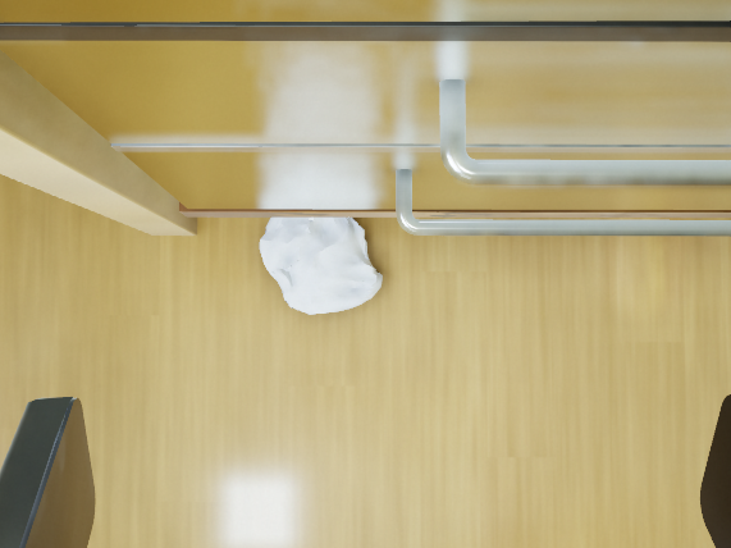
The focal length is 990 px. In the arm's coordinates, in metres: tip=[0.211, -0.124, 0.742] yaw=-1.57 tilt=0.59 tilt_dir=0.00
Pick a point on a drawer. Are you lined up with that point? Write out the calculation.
Drawer: at (184, 92)
Going straight down, the gripper lands at: (331, 332)
Gap right in the image ≈ -0.066 m
Gap up in the image ≈ 0.102 m
Image right, in the arm's axes = (cos(yaw), sin(yaw)) = (cos(-1.57), sin(-1.57)) = (0.001, -1.000)
Image up, in the arm's axes = (-sin(yaw), cos(yaw)) = (1.000, 0.001)
Move = gap right × image right + gap up × image up = -0.066 × (0.001, -1.000) + 0.102 × (1.000, 0.001) = (0.102, 0.066) m
Target = tip + move = (0.211, -0.124) + (0.102, 0.066) = (0.313, -0.058) m
Length of the move = √(0.102² + 0.066²) = 0.121 m
Lined up (within 0.02 m)? 0.121 ≥ 0.02, so no
